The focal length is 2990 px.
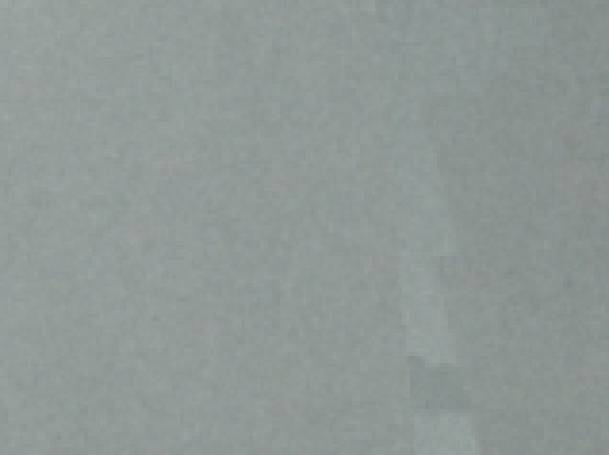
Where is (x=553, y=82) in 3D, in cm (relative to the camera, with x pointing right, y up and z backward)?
(1.5, 0.9, -18.0)

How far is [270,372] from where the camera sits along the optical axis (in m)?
0.188

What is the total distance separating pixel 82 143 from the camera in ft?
0.587

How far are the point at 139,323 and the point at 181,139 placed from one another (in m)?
0.012

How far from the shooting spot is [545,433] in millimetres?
190

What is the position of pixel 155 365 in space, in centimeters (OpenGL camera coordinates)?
(-0.9, -0.9, -18.6)

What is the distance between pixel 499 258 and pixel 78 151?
27 millimetres

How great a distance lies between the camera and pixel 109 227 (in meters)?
0.182

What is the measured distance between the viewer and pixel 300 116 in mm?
181

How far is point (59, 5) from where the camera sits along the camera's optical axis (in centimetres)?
17.5

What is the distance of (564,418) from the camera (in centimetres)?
18.9

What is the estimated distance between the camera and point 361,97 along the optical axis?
0.181 m

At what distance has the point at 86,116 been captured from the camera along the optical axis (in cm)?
17.8

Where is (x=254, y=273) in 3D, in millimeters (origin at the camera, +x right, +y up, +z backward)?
(-3, -3, -185)
